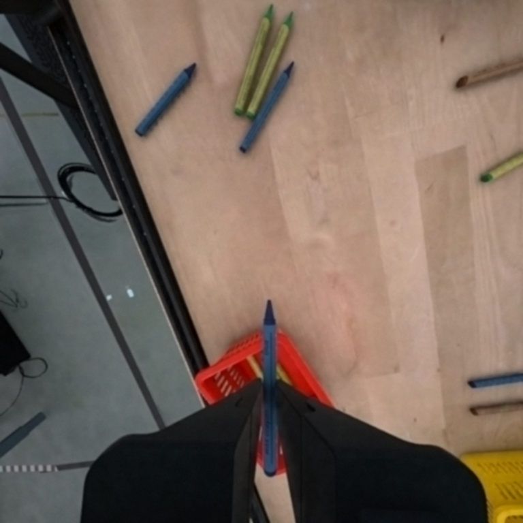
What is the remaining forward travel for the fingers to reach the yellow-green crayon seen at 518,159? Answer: 5.0 centimetres.
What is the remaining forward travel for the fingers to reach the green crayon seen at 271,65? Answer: 4.1 centimetres.
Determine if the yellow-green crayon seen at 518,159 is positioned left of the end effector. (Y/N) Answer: N.
